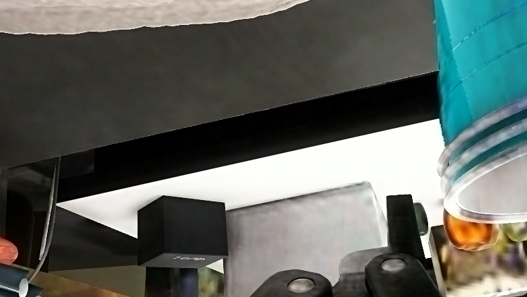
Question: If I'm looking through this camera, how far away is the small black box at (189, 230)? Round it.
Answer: 75 centimeters

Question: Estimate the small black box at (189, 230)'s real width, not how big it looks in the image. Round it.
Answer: 11 centimeters

